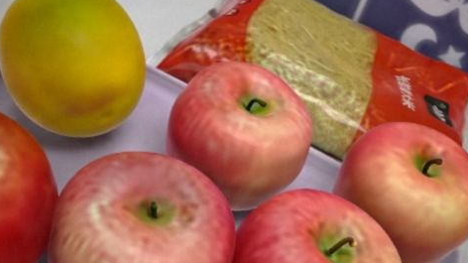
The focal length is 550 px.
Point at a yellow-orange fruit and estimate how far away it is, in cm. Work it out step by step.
Pixel: (88, 53)
Edges: (4, 81), (138, 36)
Size in pixels = sqrt((138 - 4)**2 + (81 - 36)**2) = 141 px
True size ~ 7.4 cm
Depth = focal length * true size / size in pixels = 550 * 7.4 / 141 = 28.9 cm
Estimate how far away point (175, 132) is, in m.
0.285
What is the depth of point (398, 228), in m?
0.280
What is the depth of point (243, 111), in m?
0.278
